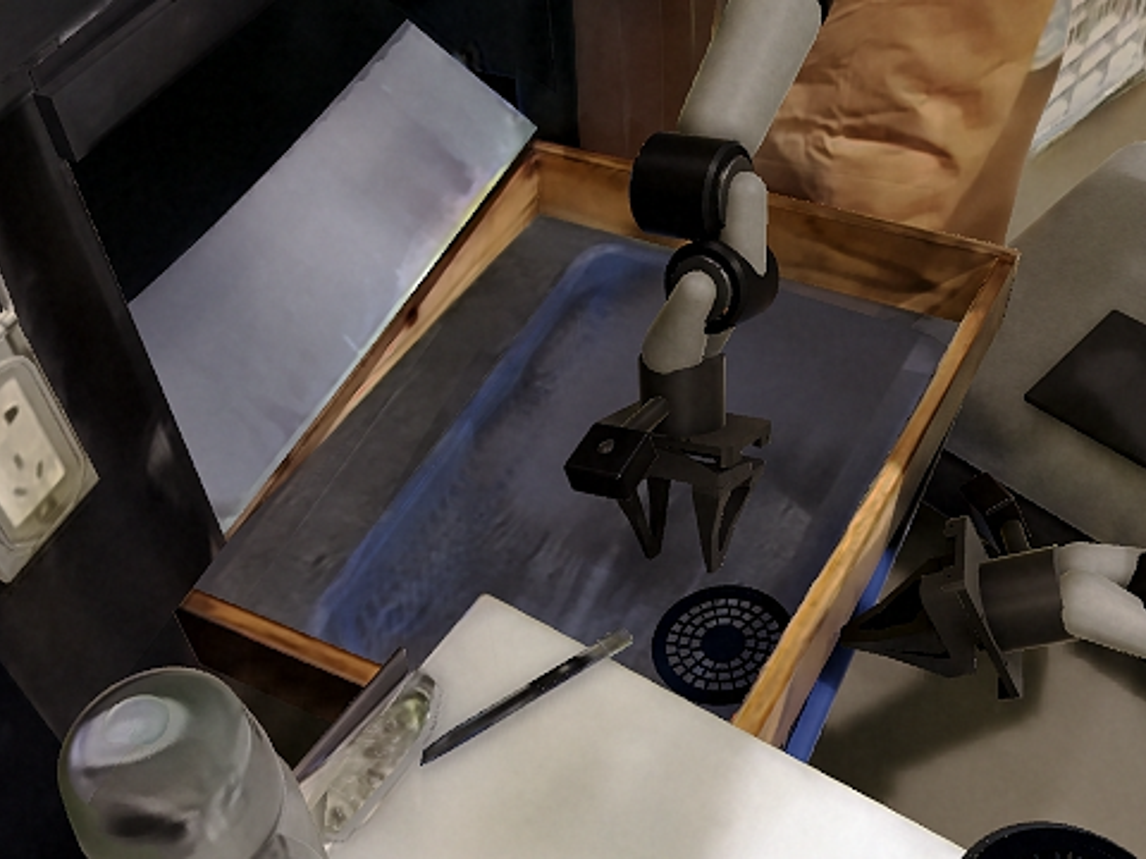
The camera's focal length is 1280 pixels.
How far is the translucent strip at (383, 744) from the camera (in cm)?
66.2
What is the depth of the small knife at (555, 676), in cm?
68.6
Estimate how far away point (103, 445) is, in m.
0.673
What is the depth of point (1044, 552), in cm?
76.1
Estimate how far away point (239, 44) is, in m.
1.013
